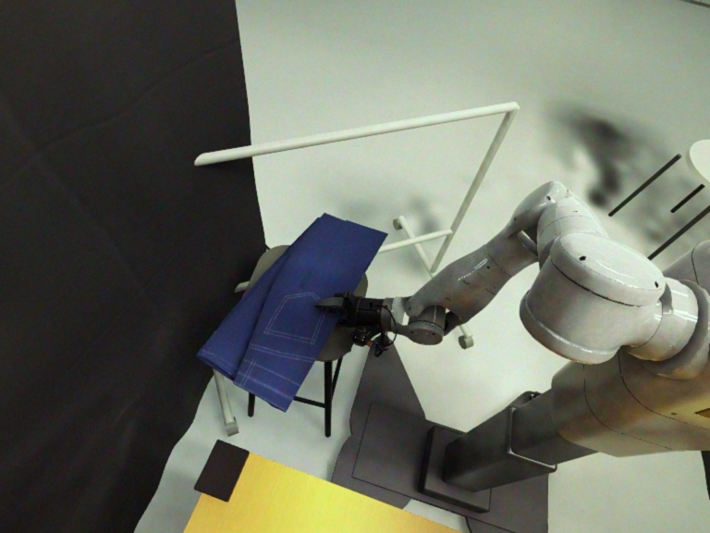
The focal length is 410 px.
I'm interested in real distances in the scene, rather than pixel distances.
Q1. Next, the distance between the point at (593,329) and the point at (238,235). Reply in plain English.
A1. Just about 96.5 cm.

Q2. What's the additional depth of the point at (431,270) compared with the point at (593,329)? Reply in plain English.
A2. Estimated 137.4 cm.

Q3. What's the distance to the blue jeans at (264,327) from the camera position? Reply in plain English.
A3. The camera is 90.9 cm from the blue jeans at (264,327).

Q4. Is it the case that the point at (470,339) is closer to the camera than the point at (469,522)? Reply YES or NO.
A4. NO.

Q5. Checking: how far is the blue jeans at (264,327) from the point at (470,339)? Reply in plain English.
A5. About 104.0 cm, straight-line.

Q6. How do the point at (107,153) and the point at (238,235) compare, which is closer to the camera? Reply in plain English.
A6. The point at (107,153) is the nearer one.

